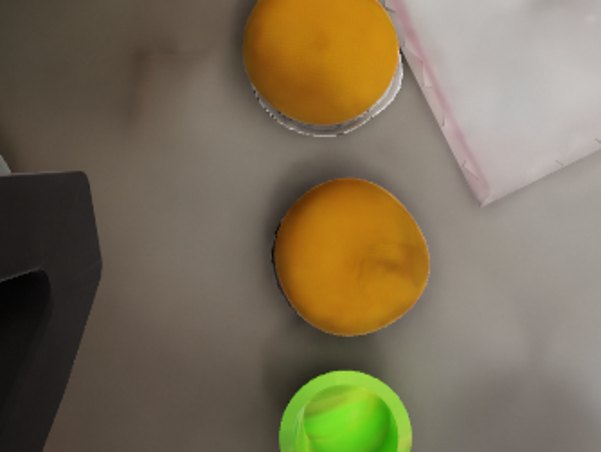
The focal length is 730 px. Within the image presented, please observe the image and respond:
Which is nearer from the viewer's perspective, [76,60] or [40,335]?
[40,335]

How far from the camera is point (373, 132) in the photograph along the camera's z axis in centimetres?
42.6

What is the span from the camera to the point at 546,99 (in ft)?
1.35

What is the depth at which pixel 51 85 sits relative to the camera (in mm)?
441

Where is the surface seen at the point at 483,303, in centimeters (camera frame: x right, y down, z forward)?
(10.8, 4.6, 42.4)

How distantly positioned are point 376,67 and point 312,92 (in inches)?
1.50

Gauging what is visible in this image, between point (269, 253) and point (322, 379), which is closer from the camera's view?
point (322, 379)

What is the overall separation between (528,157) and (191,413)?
0.811 feet

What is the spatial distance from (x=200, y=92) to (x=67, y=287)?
361 mm

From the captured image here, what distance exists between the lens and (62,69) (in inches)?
17.35

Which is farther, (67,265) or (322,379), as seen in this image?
(322,379)

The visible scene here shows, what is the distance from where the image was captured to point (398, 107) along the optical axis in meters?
0.42

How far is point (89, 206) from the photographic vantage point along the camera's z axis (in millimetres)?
91

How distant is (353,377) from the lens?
39.2 cm

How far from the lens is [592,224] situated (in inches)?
16.43

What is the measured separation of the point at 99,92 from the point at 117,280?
0.366ft

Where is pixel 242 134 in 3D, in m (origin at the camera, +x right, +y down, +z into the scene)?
(-0.034, -0.055, 0.433)
